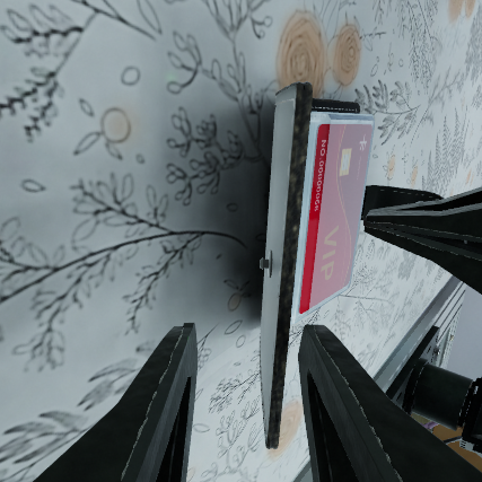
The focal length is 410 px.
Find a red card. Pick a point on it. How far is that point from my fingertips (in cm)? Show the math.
Where the fingertips would meet: at (248, 336), depth ≈ 10.7 cm
Red card: at (309, 263), depth ≈ 18.7 cm
Ahead = object depth - fingertip depth = 18.7 - 10.7 = 8.0 cm
Right of the fingertips ≈ 3.1 cm
Down from the fingertips ≈ -2.1 cm
Straight-line distance = √(ahead² + right² + down²) = √(8.0² + 3.1² + (-2.1)²) = 8.8 cm
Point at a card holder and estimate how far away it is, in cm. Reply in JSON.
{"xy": [355, 204], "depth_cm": 20.7}
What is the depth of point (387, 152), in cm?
26.9
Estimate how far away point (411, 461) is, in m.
0.06
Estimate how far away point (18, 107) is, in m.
0.09
